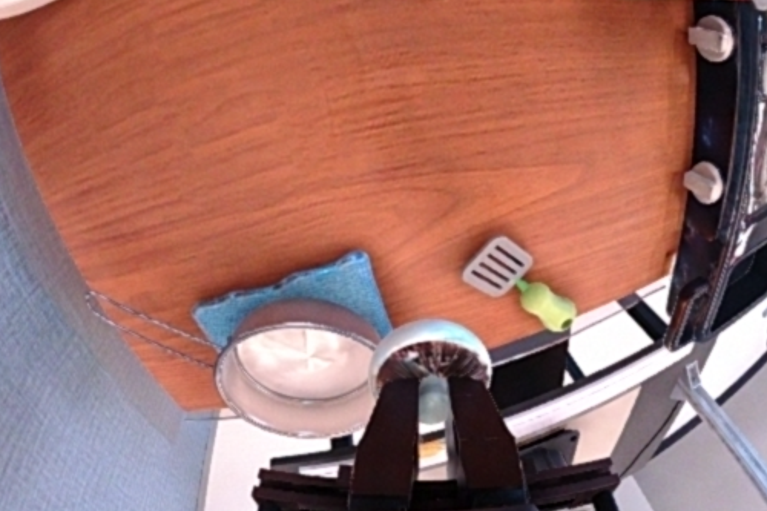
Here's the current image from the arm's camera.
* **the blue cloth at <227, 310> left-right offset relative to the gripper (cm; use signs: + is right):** -10.3
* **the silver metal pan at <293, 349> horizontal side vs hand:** left
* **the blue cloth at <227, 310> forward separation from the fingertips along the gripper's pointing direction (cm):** 5.8
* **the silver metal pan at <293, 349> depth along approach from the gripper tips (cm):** 6.7
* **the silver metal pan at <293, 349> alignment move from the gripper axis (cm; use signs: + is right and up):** (-7.2, -3.6)
